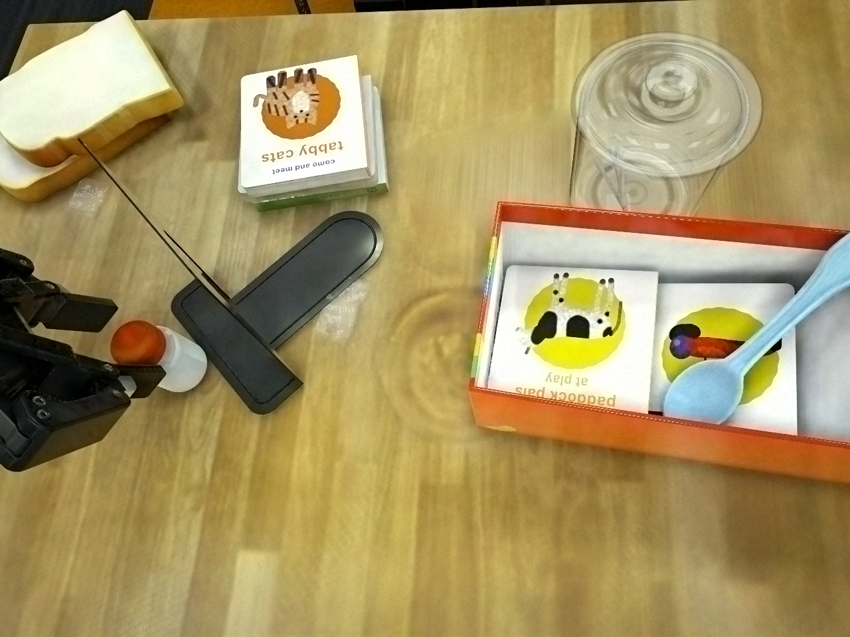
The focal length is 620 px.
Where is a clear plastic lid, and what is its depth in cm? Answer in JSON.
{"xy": [700, 95], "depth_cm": 32.8}
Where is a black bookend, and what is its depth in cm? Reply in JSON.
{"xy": [297, 288], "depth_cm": 43.1}
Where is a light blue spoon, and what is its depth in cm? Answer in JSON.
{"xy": [707, 395], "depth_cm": 33.0}
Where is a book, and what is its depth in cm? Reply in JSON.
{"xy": [384, 182], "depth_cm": 44.1}
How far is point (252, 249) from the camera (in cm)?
45.0
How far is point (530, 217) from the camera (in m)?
0.337
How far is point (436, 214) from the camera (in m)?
0.441
